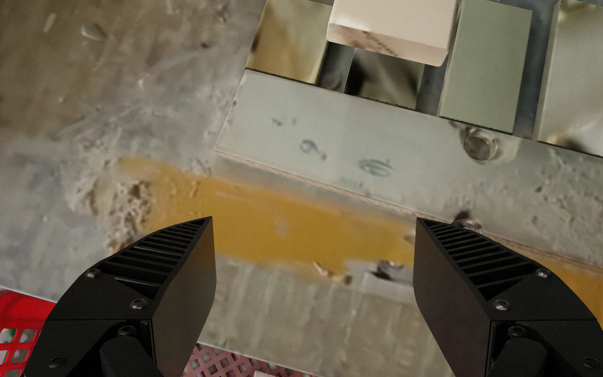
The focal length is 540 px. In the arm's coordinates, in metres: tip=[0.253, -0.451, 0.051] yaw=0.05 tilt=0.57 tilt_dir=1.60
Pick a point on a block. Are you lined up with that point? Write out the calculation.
Block: at (490, 46)
Spot straight below the gripper: (305, 284)
Error right in the picture: about 0.121 m
Error up in the picture: about 0.152 m
Picture right, in the arm's axes = (cos(yaw), sin(yaw)) = (cos(0.05), sin(0.05)) = (0.999, 0.050)
Picture up, in the arm's axes = (-sin(yaw), cos(yaw)) = (-0.050, 0.999)
Move = error right * picture right + error up * picture up = 0.121 * (0.999, 0.050) + 0.152 * (-0.050, 0.999) = (0.113, 0.158) m
Target = tip + move = (0.253, -0.451) + (0.113, 0.158) = (0.366, -0.293) m
Distance to move = sqrt(0.113^2 + 0.158^2) = 0.194 m
Lined up (within 0.02 m)? 0.194 >= 0.02, so no
